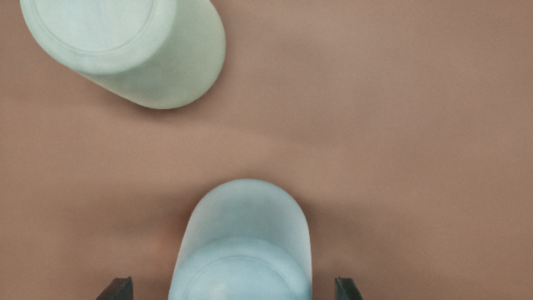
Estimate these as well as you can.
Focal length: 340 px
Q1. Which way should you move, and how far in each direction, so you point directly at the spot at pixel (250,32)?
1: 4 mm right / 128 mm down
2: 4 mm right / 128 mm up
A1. 2

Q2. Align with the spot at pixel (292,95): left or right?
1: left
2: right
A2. 2

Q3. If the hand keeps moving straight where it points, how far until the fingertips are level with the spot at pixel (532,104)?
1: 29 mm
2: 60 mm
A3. 2

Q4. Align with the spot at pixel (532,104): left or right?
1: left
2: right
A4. 2

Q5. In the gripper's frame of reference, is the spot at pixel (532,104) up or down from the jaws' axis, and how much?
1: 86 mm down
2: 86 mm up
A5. 2

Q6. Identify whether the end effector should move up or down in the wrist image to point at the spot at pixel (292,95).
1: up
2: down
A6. 1

